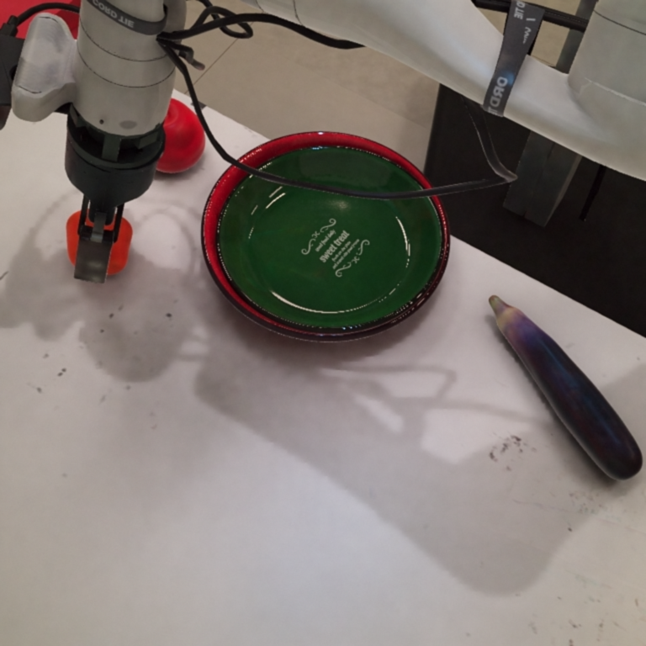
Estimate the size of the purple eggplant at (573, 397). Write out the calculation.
True size ≈ 20.8 cm
Edges: (493, 295), (635, 476)
Size in the image = sqrt((635 - 493)^2 + (476 - 295)^2) = 230 px
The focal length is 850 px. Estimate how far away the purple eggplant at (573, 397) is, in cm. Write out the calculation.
Depth = focal length * true size / size in the image = 850 * 20.8 / 230 = 76.9 cm
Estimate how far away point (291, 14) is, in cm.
47.3
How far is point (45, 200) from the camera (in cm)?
89.3
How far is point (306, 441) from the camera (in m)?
0.778
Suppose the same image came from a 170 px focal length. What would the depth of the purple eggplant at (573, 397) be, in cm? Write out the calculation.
Depth = focal length * true size / size in the image = 170 * 20.8 / 230 = 15.4 cm
